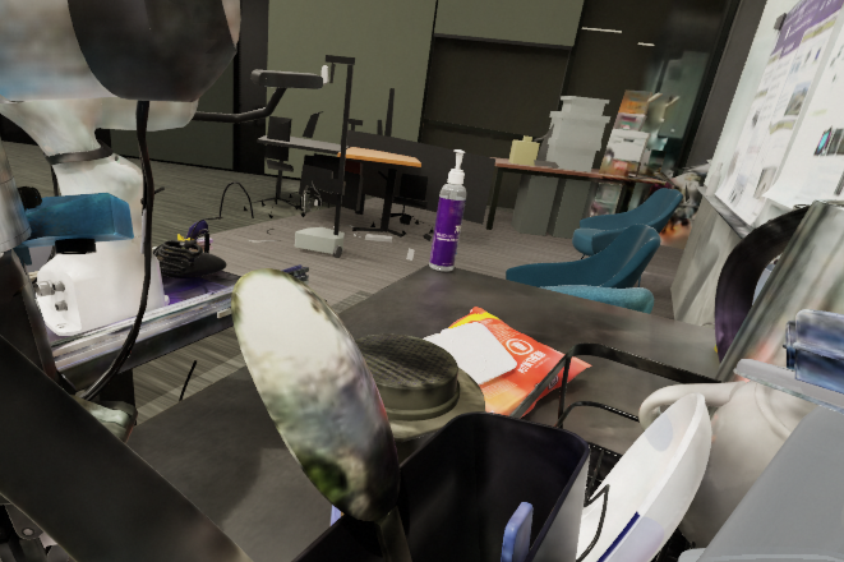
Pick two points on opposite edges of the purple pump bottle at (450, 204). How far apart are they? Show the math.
Real size ≈ 21.3 cm
Edges: (440, 270), (460, 149)
Size in pixels = √((460 − 440)² + (270 − 149)²) = 123 px
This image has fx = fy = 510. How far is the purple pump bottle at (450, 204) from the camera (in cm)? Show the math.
Depth = focal length × real size ÷ size in pixels = 510 × 21.3 ÷ 123 = 88.3 cm
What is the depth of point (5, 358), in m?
0.073
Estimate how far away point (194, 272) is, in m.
0.953
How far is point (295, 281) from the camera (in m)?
0.148
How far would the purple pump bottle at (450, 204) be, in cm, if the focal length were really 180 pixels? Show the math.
Depth = focal length × real size ÷ size in pixels = 180 × 21.3 ÷ 123 = 31.2 cm
